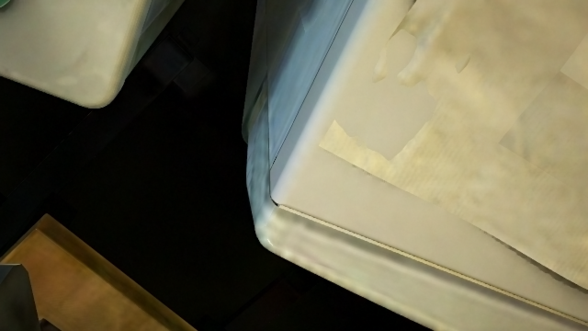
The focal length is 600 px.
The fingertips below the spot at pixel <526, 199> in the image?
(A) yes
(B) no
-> A
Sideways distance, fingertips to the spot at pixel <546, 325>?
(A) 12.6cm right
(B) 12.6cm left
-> A
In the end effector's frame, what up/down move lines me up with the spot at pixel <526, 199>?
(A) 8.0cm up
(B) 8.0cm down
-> B
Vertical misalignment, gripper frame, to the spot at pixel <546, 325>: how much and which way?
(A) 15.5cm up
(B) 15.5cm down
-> B
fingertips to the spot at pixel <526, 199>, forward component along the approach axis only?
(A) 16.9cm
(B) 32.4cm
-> A
